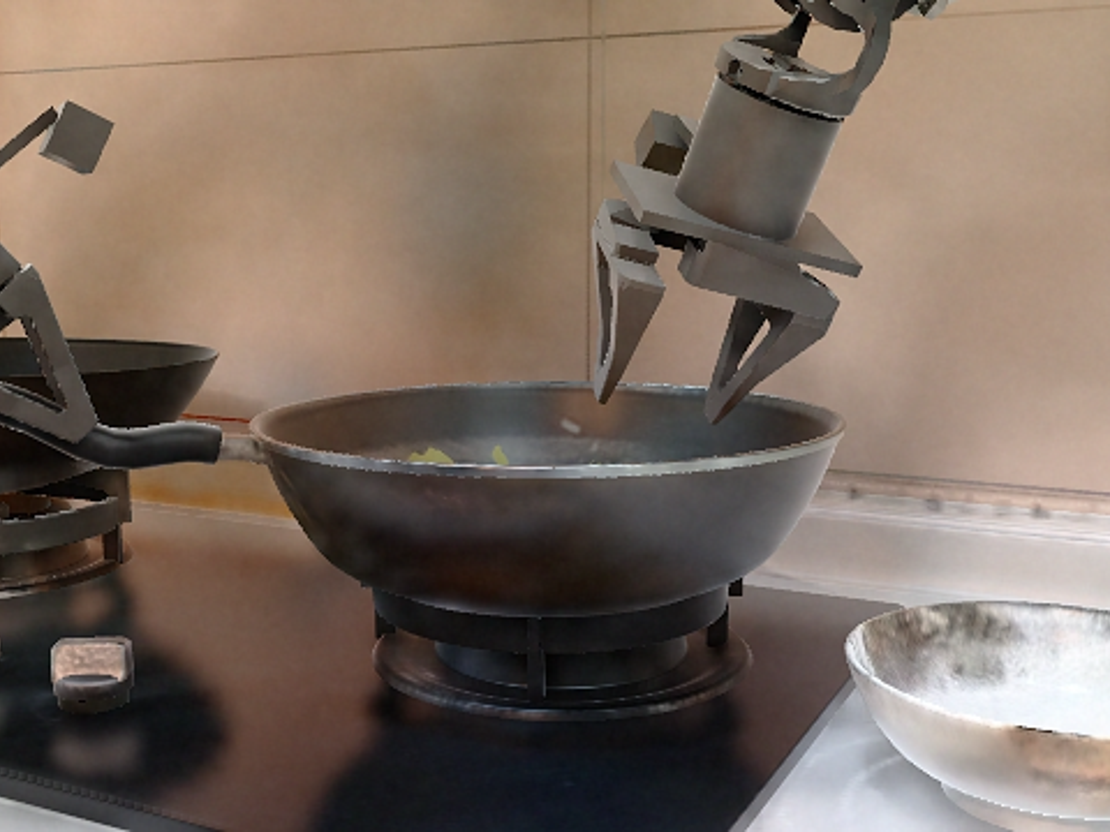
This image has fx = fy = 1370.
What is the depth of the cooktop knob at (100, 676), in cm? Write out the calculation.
True span ≈ 4.0 cm
Endpoints: (51, 676), (134, 676)
Span in the image = 134 − 51 = 83 px
Distance = focal length × true span ÷ span in the image = 1370 × 4.0 ÷ 83 = 66.0 cm
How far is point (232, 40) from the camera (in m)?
1.131
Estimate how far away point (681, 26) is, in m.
0.959
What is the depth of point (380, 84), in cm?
107.4
